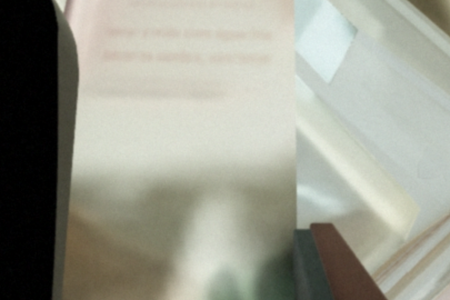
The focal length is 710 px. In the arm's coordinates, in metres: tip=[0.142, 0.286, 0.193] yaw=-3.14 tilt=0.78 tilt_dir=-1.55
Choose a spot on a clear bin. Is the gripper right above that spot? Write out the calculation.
Clear bin: at (378, 280)
Going straight down, the gripper lands: below the picture
Gap right in the picture ~ 0.067 m
Gap up in the picture ~ 0.062 m
Picture right, in the arm's axes = (cos(yaw), sin(yaw)) = (cos(-3.14), sin(-3.14)) = (-1.000, -0.002)
Picture up, in the arm's axes = (-sin(yaw), cos(yaw)) = (0.002, -1.000)
Move = gap right * picture right + gap up * picture up = 0.067 * (-1.000, -0.002) + 0.062 * (0.002, -1.000) = (-0.067, -0.062) m
Target = tip + move = (0.142, 0.286) + (-0.067, -0.062) = (0.075, 0.224) m
Distance to move = sqrt((-0.067)**2 + (-0.062)**2) = 0.091 m
Lined up (within 0.02 m)? 0.091 >= 0.02, so no
